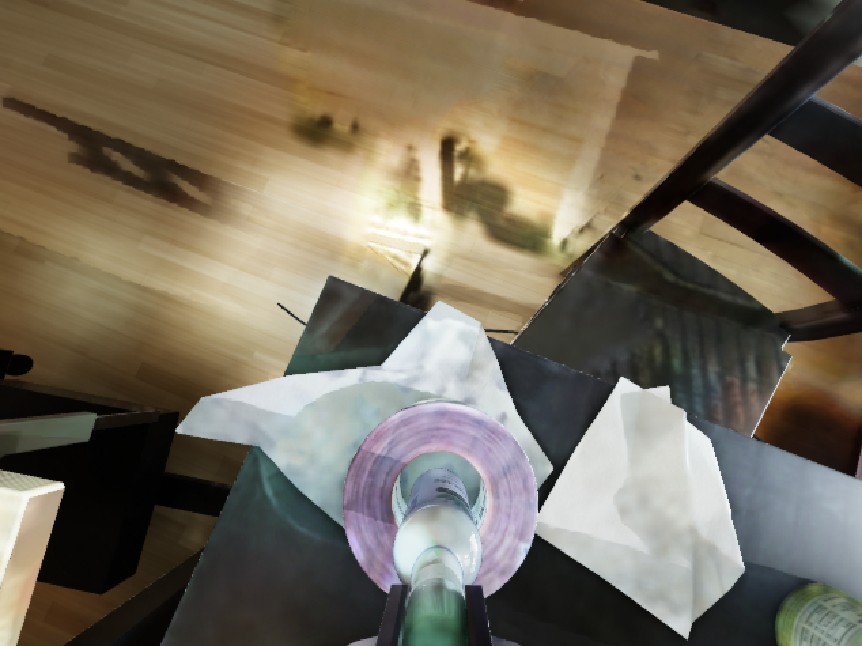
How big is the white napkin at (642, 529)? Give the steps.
Actual size ≈ 15.5 cm
Edges: (607, 580), (707, 438)
Apparent size = sqrt((707 - 607)^2 + (580 - 438)^2) = 174 px
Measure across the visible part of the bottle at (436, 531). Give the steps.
Actual size ≈ 4.5 cm
Edges: (398, 530), (479, 534)
Apparent size = sqrt((479 - 398)^2 + (534 - 530)^2) = 81 px
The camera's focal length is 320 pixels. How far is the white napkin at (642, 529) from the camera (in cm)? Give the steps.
Depth = focal length * actual size / apparent size = 320 * 15.5 / 174 = 28.5 cm
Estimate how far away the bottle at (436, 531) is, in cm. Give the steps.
Depth = focal length * actual size / apparent size = 320 * 4.5 / 81 = 17.8 cm
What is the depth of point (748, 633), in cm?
28.1
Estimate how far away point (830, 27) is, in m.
0.323
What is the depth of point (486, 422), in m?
0.256
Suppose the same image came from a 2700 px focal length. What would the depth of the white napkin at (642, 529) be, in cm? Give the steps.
Depth = focal length * actual size / apparent size = 2700 * 15.5 / 174 = 240.5 cm
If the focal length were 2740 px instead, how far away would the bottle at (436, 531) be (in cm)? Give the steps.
Depth = focal length * actual size / apparent size = 2740 * 4.5 / 81 = 152.2 cm
